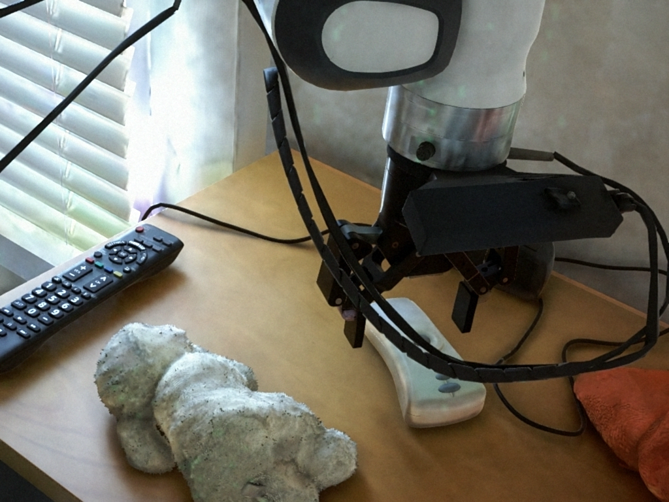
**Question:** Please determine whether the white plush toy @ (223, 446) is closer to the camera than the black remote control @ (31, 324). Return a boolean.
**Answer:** true

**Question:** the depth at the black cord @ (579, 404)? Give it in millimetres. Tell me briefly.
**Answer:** About 825 mm from the camera.

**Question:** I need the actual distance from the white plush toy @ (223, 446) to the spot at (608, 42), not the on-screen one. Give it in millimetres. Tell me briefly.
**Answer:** Approximately 480 mm.

